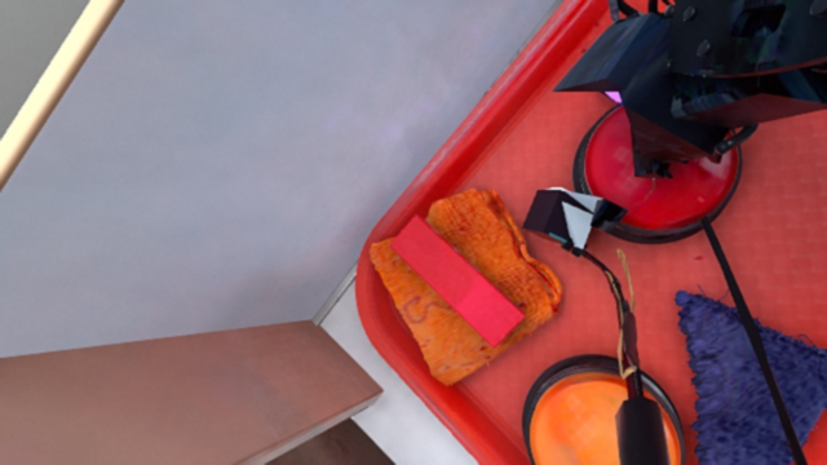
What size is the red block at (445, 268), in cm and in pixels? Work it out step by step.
Physical size ~ 8.3 cm
Opposite edges: (403, 229), (511, 331)
Apparent size = sqrt((511 - 403)**2 + (331 - 229)**2) = 149 px
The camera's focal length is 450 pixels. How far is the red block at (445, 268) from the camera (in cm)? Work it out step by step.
Distance = focal length * physical size / apparent size = 450 * 8.3 / 149 = 25.1 cm
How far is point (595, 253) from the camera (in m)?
0.262
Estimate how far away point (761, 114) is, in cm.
14.0
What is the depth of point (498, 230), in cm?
26.4
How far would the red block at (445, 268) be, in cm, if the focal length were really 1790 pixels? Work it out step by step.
Distance = focal length * physical size / apparent size = 1790 * 8.3 / 149 = 99.7 cm
